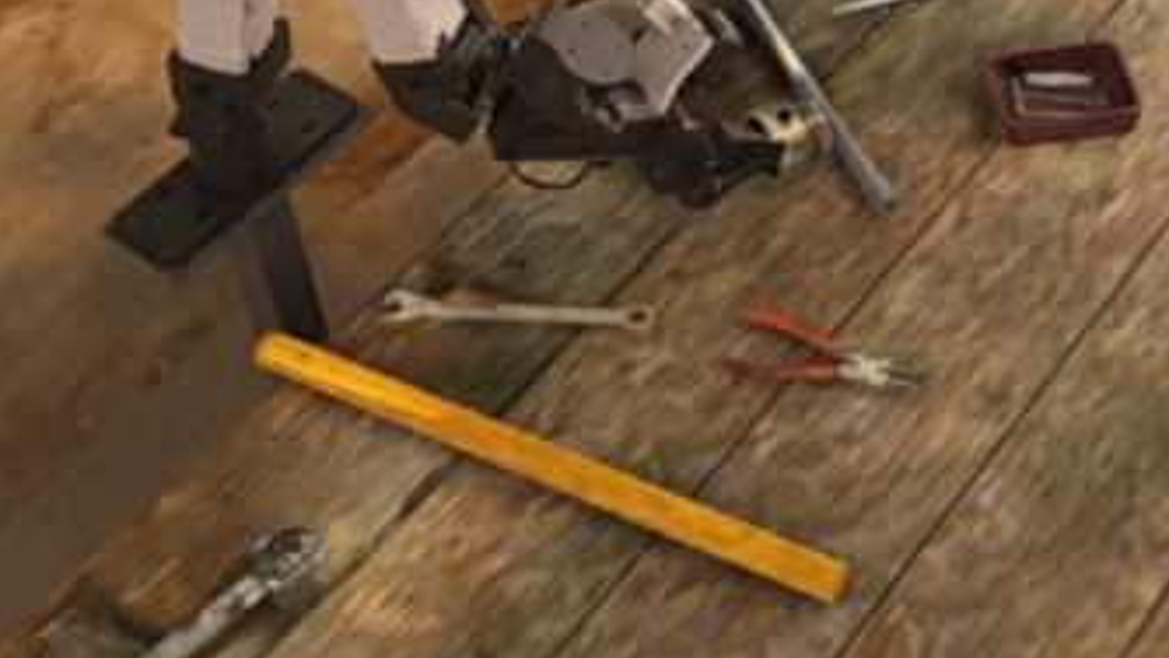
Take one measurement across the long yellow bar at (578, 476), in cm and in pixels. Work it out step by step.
Actual span ≈ 44.1 cm
Edge pixels: (259, 346), (842, 585)
Span in pixels = √((842 - 259)² + (585 - 346)²) = 630 px
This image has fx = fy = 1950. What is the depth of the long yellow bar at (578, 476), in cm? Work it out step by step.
Depth = focal length · actual span / span in pixels = 1950 · 44.1 / 630 = 136.5 cm
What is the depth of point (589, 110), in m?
1.274
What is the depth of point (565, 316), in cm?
139.6
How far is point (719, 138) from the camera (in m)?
1.370
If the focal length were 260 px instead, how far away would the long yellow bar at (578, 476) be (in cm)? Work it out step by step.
Depth = focal length · actual span / span in pixels = 260 · 44.1 / 630 = 18.2 cm
